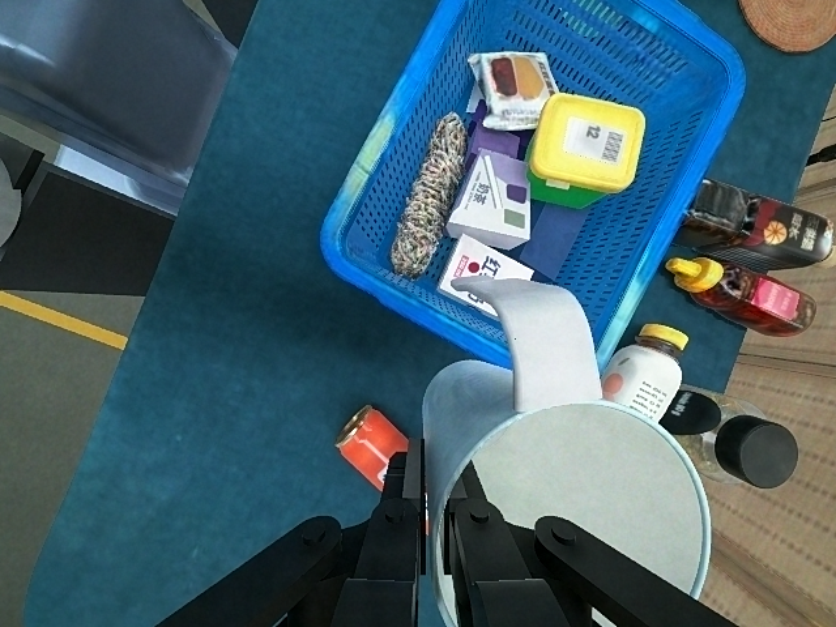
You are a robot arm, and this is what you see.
**Question:** How far is the dark red syrup bottle seen at (775,298) displaced sideways from the gripper fingers in inches? Return JSON. Use signs: + is right.
**Answer:** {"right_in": 15.7}

**Question:** If the hand keeps moving straight where it points, how far until the fingertips are level with the dark red syrup bottle seen at (775,298) in inches? Return JSON.
**Answer:** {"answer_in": 7.5}

**Question:** Using the camera on my hand, how far up or down is the dark red syrup bottle seen at (775,298) from where I point in inches? Return JSON. Positive means up.
**Answer:** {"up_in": 3.0}

**Question:** Tell me the up/down offset of the yellow lidded tub seen at (568,163) relative to the end effector's line of sight in the wrist image. Give it in inches. Return JSON. Count up as positive.
**Answer:** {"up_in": 7.4}

**Question:** How much should the claw move across and up or down to aim at the white snack packet seen at (502,79) in inches? Return JSON. Count right and up as positive.
**Answer:** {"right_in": 3.1, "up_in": 11.6}

